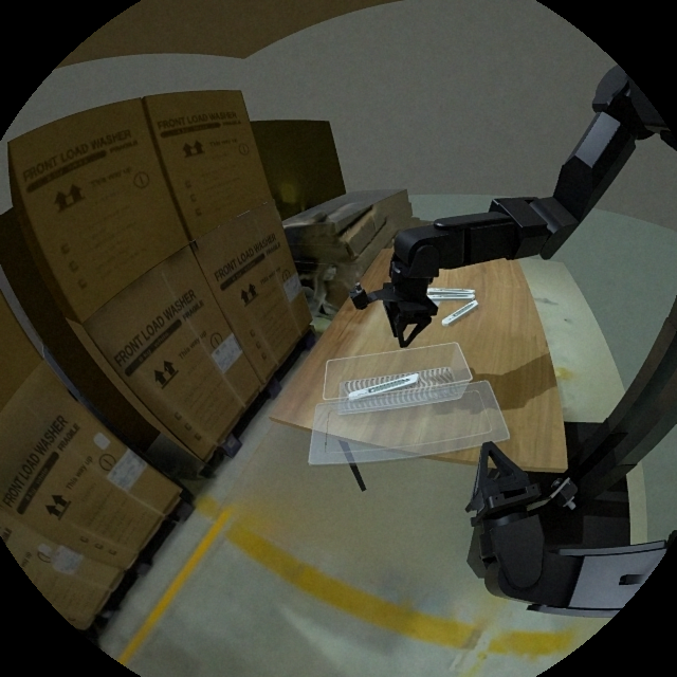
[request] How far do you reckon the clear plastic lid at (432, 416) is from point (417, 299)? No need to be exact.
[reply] Close to 18 cm.
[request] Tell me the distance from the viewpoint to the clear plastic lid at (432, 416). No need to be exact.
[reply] Depth: 37 cm.
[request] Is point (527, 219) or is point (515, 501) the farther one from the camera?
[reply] That would be point (527, 219).
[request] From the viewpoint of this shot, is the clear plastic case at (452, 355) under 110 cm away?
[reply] yes
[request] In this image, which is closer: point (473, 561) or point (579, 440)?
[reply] Point (473, 561) sits closer.
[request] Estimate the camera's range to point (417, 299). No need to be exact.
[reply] The depth is 42 cm.
